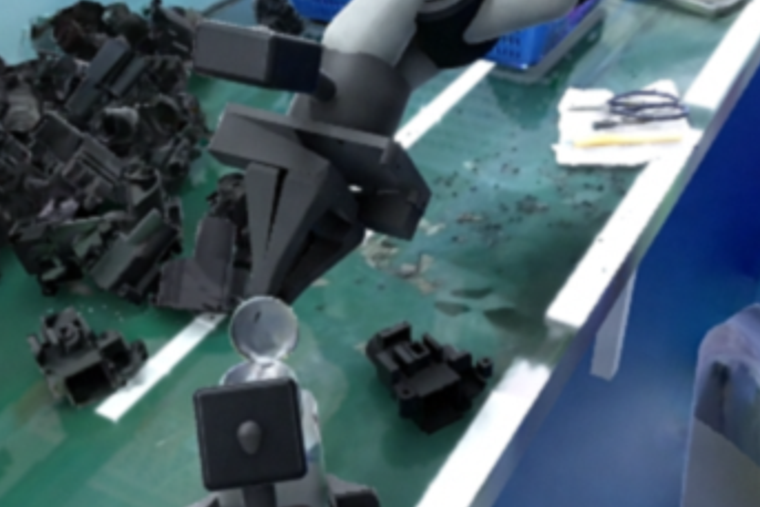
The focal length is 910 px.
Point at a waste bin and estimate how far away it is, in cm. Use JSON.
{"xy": [741, 450], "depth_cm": 114.3}
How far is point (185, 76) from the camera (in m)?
0.931
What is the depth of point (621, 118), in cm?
88.0
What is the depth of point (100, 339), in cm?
61.3
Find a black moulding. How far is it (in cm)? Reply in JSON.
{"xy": [136, 268], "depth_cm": 68.3}
